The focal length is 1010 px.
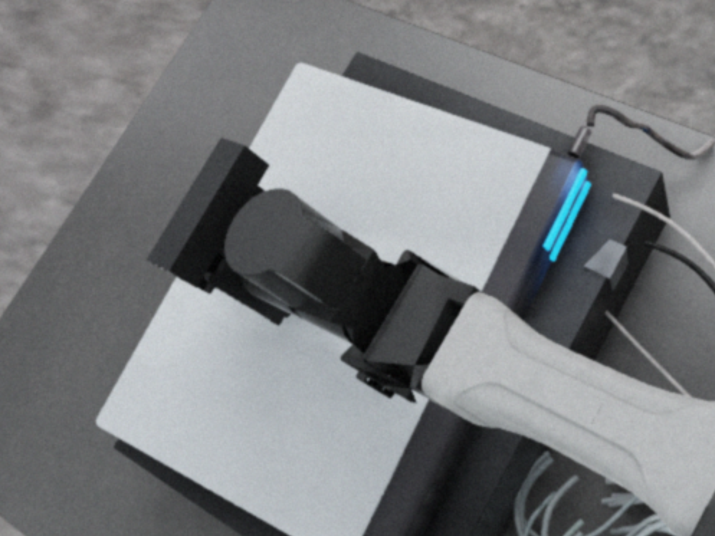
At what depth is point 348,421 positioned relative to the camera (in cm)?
73.9

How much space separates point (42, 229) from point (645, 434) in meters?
2.103

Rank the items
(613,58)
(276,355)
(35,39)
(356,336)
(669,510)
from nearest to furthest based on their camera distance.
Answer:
(669,510) → (356,336) → (276,355) → (613,58) → (35,39)

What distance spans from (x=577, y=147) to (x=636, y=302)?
0.507ft

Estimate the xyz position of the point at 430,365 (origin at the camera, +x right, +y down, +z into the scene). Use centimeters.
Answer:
(4.1, 5.4, 56.1)

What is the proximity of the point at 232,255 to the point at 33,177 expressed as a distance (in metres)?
1.978

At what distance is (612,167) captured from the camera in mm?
780

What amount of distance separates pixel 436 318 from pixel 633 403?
0.138 metres

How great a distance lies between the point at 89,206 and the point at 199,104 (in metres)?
0.155

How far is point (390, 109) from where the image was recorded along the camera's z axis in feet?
2.667

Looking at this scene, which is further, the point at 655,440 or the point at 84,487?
the point at 84,487

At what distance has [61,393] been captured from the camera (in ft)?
3.273

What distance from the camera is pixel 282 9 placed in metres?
1.063

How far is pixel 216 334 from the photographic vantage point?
2.618ft

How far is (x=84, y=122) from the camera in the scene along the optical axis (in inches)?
96.06

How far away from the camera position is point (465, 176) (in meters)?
0.772

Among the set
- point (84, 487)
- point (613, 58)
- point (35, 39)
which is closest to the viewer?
point (84, 487)

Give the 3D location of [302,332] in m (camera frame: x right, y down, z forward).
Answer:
(-0.041, 0.049, 0.774)

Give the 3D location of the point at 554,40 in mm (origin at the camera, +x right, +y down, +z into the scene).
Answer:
(409, -473, 2052)

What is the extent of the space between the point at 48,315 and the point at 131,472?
195 mm

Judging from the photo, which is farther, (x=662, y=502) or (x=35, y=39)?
(x=35, y=39)

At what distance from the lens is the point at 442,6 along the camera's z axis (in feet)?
7.153

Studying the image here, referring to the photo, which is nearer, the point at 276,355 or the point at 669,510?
the point at 669,510
